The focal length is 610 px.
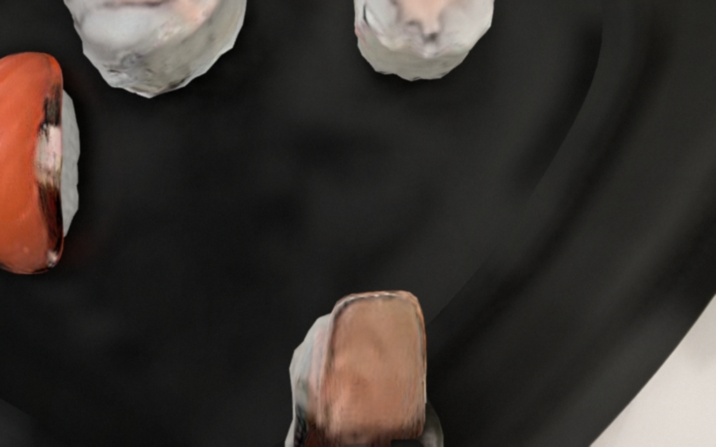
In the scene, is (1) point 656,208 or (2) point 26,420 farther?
(2) point 26,420

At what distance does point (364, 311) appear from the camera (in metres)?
0.101

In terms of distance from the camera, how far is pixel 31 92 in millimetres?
173

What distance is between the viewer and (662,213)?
0.508ft

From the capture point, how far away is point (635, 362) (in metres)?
0.141

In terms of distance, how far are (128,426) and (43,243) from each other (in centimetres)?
6.7

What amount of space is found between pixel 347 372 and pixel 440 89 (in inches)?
4.67

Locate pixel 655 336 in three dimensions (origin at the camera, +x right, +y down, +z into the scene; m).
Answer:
(0.068, 0.026, 0.141)

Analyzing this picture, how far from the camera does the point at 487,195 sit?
19.5 centimetres

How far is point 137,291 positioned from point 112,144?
0.048m

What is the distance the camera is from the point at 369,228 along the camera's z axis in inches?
7.70

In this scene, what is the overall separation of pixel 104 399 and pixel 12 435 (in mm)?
32

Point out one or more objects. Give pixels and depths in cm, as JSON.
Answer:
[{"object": "eel nigiri", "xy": [368, 362], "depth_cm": 9.8}]

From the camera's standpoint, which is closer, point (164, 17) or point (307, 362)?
point (307, 362)

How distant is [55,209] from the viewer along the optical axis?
17.5cm

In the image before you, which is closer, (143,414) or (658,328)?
(658,328)

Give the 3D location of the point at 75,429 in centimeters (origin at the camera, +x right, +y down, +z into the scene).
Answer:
(-9.2, 6.7, 20.0)

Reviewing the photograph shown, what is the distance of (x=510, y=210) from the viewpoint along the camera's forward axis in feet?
0.641
